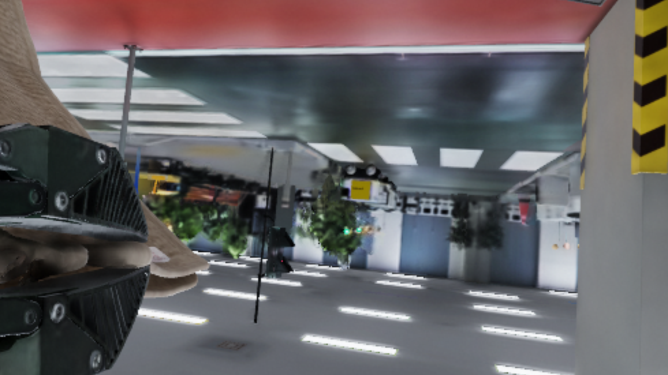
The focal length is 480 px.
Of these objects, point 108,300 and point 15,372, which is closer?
point 15,372

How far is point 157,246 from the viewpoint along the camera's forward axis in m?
0.269

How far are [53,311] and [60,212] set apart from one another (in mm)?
26

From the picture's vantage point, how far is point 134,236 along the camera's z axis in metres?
0.182

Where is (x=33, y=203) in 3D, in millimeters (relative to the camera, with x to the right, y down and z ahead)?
(-75, 4, 116)

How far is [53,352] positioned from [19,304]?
0.019 meters

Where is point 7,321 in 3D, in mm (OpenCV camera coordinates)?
(-74, 30, 106)

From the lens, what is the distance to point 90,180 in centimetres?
14.3

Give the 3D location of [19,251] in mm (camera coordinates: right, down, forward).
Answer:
(-91, 19, 135)

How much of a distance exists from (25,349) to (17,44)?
28.6 cm

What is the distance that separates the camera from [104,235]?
0.581ft

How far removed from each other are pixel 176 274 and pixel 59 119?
0.137 m

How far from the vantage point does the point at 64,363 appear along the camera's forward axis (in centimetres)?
12.6

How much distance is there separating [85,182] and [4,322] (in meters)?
0.047

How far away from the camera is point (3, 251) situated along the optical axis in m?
0.134

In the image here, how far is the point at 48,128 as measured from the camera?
0.406ft

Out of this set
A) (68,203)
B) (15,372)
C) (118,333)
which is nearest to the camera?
(15,372)

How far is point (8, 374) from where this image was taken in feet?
0.348

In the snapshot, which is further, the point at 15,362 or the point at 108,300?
the point at 108,300

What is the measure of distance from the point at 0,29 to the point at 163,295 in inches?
8.63

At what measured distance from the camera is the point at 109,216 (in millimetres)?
153

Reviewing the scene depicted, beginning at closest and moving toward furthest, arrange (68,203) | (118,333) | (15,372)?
1. (15,372)
2. (68,203)
3. (118,333)

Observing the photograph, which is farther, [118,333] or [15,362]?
[118,333]
